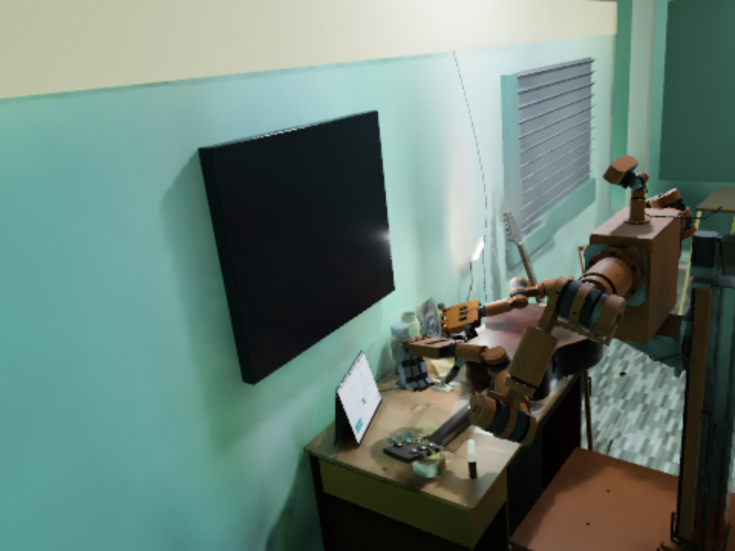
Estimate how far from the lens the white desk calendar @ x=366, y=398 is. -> 2.09 meters
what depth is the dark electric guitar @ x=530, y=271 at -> 2.98 meters
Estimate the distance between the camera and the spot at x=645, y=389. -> 3.31 meters
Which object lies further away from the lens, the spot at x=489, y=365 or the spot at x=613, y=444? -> The spot at x=613, y=444
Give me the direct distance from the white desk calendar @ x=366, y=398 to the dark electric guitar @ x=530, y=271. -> 1.26 meters
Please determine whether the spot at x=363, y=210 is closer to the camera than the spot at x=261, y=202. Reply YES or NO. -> NO
